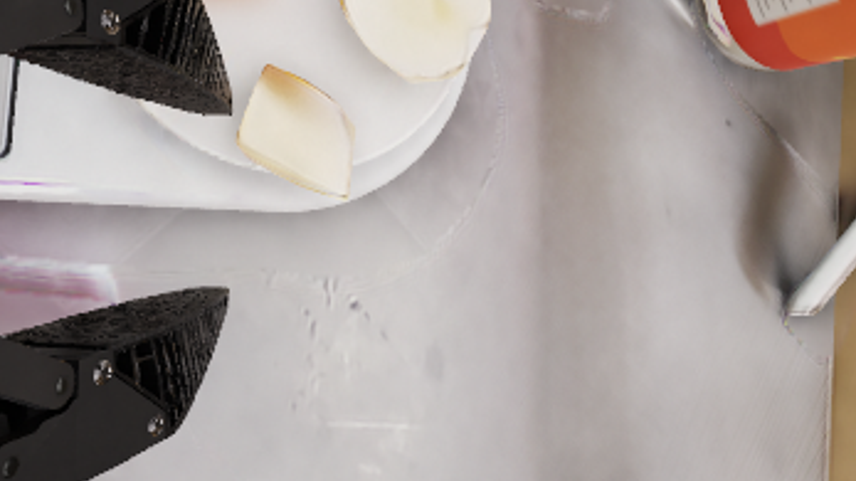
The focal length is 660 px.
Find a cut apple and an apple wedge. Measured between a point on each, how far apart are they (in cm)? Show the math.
Cut apple: pixel (393, 8), depth: about 24.3 cm
Apple wedge: pixel (282, 127), depth: about 23.6 cm
Difference across the image: about 5.9 cm
Depth difference = 24.3 - 23.6 = 0.7 cm
Total distance = sqrt(difference across the image^2 + depth difference^2) = sqrt(5.9^2 + 0.7^2) = 5.9 cm
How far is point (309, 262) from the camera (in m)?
0.296
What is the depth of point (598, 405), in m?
0.355
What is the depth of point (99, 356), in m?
0.126
